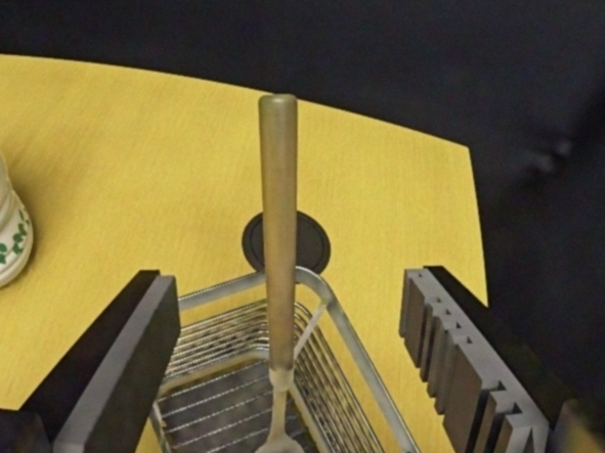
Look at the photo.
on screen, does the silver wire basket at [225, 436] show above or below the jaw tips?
Below.

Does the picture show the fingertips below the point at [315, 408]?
No.

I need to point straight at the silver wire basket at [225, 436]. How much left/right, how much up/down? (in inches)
Left 1.1 in, down 4.9 in.

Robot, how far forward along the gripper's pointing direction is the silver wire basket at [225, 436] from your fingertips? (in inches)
4.4 in.

